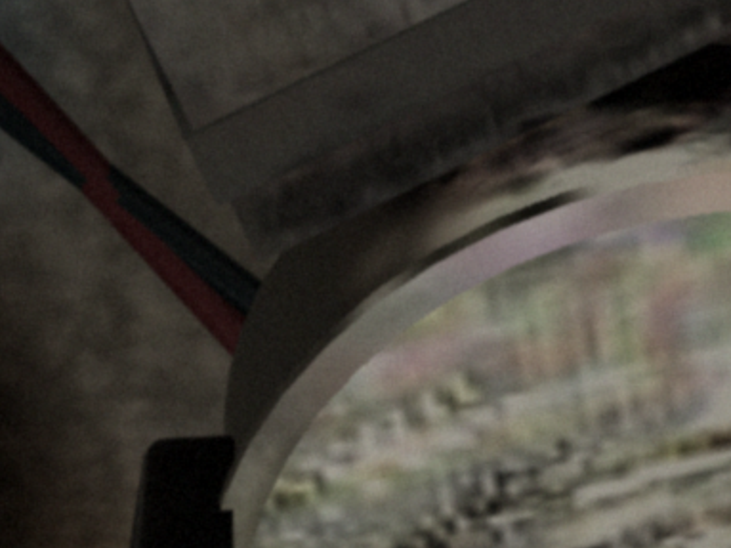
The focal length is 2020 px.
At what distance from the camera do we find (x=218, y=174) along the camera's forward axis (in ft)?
0.397

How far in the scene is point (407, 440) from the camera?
0.497ft

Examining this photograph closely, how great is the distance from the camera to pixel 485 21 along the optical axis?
12.1 centimetres

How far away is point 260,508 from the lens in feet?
0.474

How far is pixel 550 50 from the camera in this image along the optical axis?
123 mm

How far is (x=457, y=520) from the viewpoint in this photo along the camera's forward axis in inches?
6.09

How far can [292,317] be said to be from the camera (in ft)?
0.491

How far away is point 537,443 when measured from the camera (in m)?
0.151

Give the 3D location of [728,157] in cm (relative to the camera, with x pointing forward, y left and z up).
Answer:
(13.7, -2.5, 0.8)

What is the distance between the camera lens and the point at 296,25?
0.120 meters
